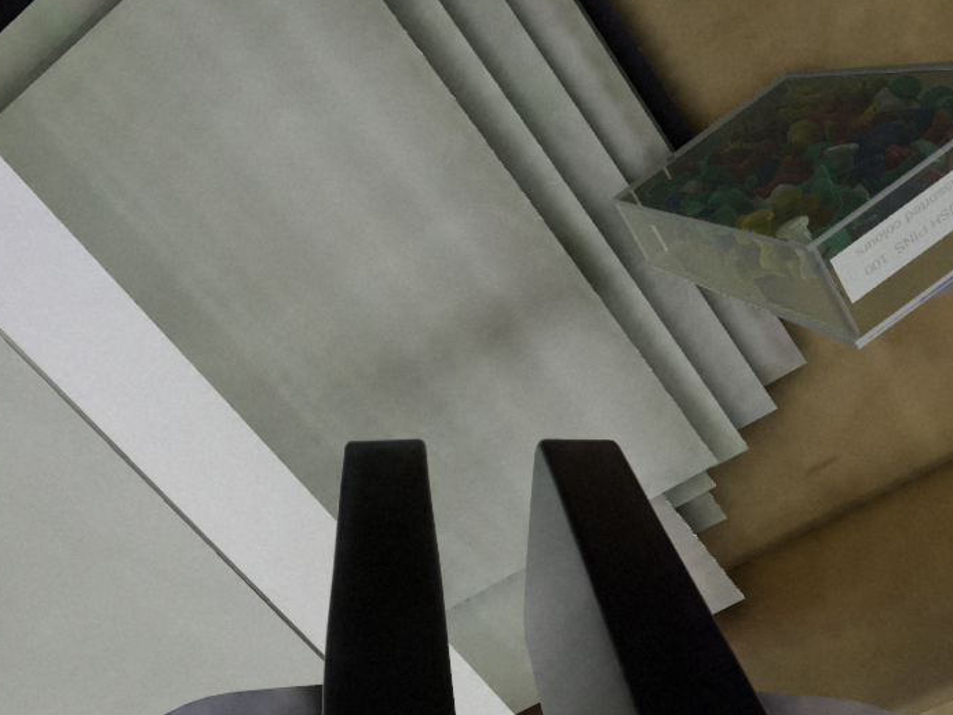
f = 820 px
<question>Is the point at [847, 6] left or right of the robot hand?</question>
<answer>Right.</answer>
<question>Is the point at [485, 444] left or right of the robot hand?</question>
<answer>Right.</answer>
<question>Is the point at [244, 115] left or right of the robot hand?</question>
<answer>Left.</answer>
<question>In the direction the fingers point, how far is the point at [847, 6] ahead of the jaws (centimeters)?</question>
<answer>~19.8 cm.</answer>
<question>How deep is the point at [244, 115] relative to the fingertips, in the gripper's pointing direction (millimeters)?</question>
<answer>~182 mm.</answer>
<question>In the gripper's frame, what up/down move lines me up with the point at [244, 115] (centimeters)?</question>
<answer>1.3 cm up.</answer>
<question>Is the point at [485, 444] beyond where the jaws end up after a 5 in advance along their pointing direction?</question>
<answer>Yep.</answer>
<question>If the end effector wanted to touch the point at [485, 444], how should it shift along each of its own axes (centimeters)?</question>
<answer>2.7 cm right, 9.7 cm down, 18.2 cm forward.</answer>
